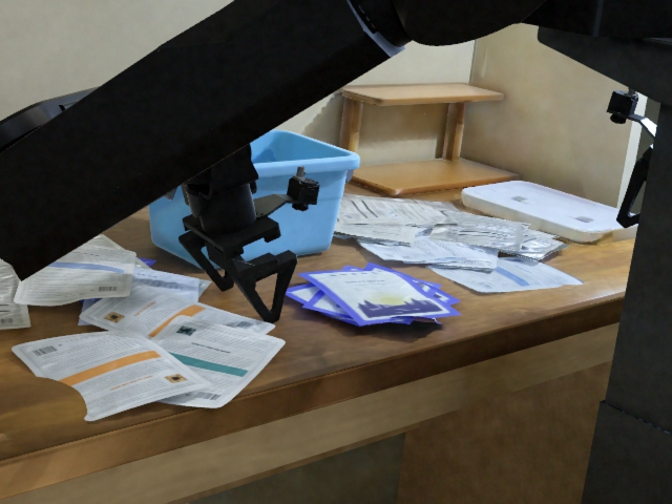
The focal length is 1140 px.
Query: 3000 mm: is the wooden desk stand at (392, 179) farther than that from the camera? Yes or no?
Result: No.
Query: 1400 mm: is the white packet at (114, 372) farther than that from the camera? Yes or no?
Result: No.
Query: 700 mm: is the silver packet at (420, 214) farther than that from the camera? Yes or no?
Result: Yes.
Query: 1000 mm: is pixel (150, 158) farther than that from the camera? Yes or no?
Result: No.
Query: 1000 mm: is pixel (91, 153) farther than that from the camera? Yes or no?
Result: No.
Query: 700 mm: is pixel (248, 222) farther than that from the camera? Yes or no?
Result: Yes.
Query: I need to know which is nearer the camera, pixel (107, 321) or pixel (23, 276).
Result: Closer: pixel (23, 276)
